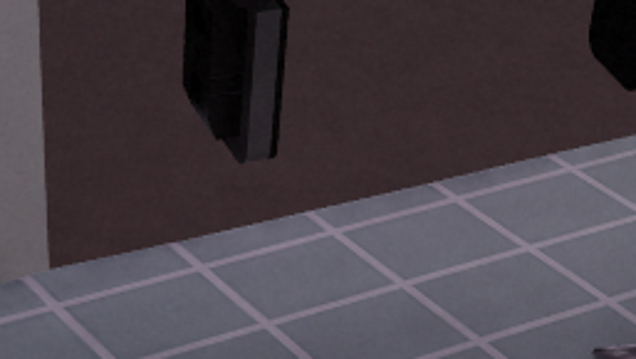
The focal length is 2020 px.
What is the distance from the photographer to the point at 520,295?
60.0 cm

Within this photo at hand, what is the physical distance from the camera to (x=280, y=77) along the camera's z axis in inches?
15.57

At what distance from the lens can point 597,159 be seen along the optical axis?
26.99 inches

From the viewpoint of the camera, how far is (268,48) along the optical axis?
15.36 inches

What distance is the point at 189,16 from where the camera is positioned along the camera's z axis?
39.8cm

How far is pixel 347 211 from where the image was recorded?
2.119ft

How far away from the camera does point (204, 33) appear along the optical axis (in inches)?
15.44

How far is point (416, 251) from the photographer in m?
0.623

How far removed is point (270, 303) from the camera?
0.592 metres
